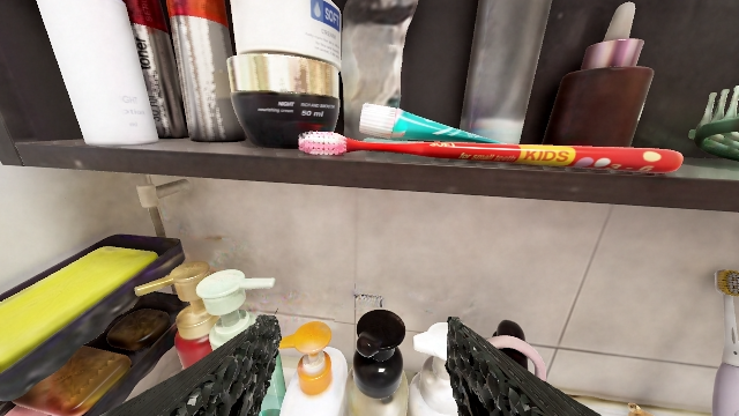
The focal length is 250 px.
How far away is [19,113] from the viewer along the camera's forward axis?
0.156 m

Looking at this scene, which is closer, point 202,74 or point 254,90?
point 254,90

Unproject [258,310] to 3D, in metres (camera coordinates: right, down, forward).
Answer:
(-0.155, 0.142, 0.340)

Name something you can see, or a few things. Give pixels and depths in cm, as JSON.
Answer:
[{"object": "teal toothpaste tube", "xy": [412, 123], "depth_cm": 15.0}, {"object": "white bottle", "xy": [94, 56], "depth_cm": 13.7}, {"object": "black gold cream jar", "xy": [277, 113], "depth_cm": 14.8}, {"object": "pump bottle", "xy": [373, 366], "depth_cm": 20.6}, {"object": "yellow rectangular block", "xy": [84, 287], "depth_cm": 18.8}]

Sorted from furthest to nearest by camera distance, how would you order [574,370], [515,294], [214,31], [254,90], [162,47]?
[574,370] > [515,294] > [162,47] > [214,31] > [254,90]

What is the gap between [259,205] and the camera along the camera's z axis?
286mm

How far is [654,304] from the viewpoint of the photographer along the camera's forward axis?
26.5cm

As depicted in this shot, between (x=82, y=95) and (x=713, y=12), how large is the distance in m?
0.410

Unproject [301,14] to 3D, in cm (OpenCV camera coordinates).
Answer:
(-3.8, -11.0, 13.9)

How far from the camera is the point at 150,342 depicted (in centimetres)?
23.1

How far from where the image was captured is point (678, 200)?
11.6 centimetres

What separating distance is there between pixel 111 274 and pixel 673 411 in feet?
2.082

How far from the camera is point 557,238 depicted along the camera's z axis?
0.837ft

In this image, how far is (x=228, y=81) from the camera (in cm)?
18.5

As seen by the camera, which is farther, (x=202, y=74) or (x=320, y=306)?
(x=320, y=306)

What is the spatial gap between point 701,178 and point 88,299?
0.370 m

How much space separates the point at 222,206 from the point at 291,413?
22.4 cm

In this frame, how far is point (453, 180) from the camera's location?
0.126 meters
